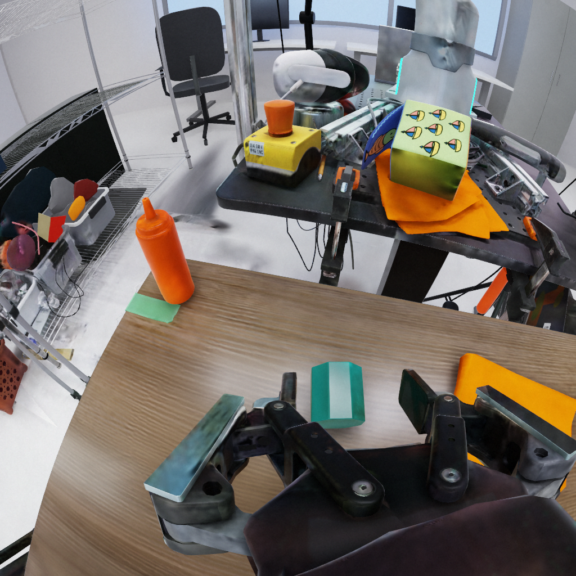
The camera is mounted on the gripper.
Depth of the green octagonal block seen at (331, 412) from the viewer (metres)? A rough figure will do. 0.17m
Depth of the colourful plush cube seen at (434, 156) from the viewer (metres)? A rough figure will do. 0.23m
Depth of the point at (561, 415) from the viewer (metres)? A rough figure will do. 0.16m
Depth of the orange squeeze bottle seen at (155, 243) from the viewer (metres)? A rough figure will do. 0.21m
